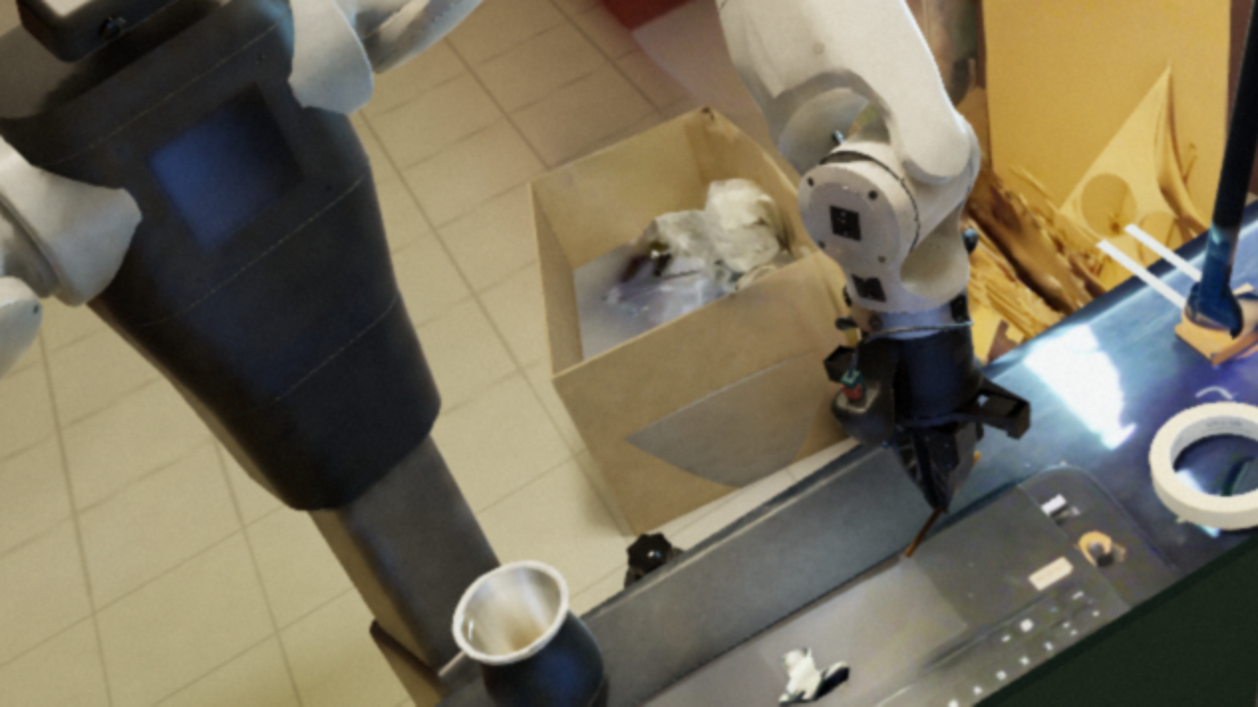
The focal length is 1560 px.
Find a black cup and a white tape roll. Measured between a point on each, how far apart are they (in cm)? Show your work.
Black cup: at (531, 602), depth: about 111.1 cm
White tape roll: at (1241, 414), depth: about 114.1 cm
Gap in the image plane: about 53.2 cm
Depth gap = 114.1 - 111.1 = 3.0 cm
Total distance = sqrt(gap in the image plane^2 + depth gap^2) = sqrt(53.2^2 + 3.0^2) = 53.3 cm
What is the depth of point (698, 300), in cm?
226.4
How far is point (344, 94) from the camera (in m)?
1.08
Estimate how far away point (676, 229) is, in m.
2.29
